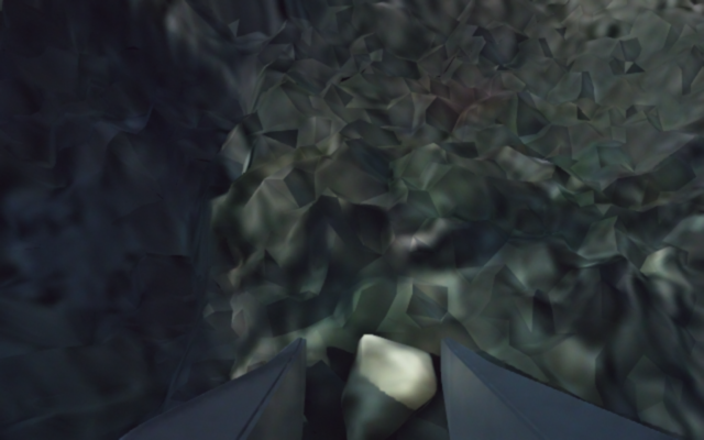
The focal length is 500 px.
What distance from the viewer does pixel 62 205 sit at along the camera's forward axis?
0.702 ft

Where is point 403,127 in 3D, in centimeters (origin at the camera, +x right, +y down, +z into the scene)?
(2.5, -4.5, 24.2)

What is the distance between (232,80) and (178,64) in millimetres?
27

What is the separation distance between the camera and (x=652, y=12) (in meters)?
0.301

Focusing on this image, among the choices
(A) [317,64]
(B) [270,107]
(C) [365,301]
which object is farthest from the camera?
(A) [317,64]

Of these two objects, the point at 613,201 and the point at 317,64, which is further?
the point at 317,64

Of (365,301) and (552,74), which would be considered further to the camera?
(552,74)

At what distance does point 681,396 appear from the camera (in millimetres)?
154

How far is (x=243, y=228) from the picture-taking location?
7.54 inches

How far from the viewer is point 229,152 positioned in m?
0.220

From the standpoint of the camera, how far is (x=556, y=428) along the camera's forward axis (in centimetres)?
8.1

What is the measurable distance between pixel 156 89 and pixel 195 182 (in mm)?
57

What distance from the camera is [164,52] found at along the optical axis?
9.80 inches

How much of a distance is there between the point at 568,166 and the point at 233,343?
0.177 m

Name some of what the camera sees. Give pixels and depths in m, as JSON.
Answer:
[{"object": "small angular grey-white chunk", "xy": [408, 381], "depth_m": 0.141}]

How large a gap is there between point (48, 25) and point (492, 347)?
9.92 inches

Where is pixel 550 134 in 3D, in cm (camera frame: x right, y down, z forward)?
(10.0, -4.3, 25.3)

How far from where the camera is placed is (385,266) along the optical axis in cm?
17.4
